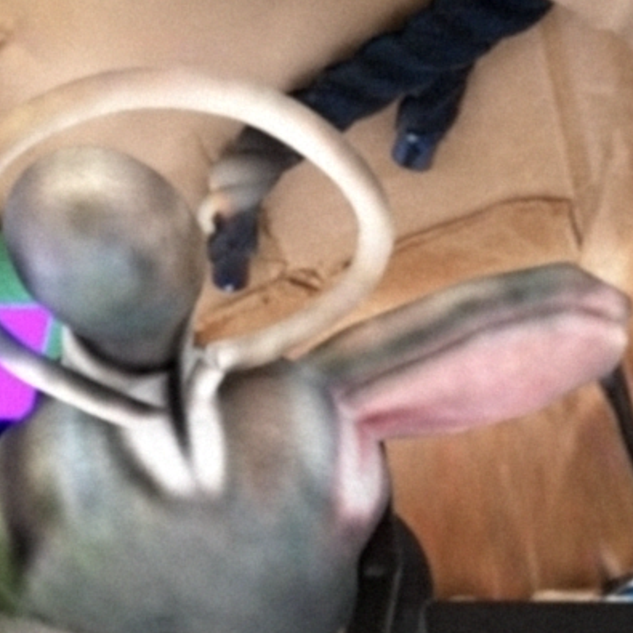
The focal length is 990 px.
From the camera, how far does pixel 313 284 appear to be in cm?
31.9

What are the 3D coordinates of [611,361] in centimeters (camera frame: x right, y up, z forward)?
(2.6, -0.4, 8.8)

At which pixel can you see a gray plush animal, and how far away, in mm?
(193, 495), 81 mm

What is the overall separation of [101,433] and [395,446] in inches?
9.25

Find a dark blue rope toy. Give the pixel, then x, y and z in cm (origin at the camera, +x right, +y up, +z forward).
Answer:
(455, 45), at (3.4, 6.6, 24.5)

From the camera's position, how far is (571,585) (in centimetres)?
24.2

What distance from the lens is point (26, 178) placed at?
0.08 m

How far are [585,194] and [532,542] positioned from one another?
0.346 ft

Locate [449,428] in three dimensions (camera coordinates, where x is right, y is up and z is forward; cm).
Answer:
(1.2, -1.0, 9.2)

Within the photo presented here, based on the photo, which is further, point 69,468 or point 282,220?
point 282,220

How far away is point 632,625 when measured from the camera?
77 mm

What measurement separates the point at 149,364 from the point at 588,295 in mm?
38

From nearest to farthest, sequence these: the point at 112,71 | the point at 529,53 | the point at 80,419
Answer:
the point at 112,71 < the point at 80,419 < the point at 529,53

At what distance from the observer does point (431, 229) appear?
0.31 meters

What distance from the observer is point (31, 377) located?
0.08 meters

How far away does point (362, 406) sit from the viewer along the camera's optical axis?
9.0 cm

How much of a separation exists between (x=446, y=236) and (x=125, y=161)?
23.4cm

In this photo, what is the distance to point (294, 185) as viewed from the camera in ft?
0.96

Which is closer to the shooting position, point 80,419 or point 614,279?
point 80,419
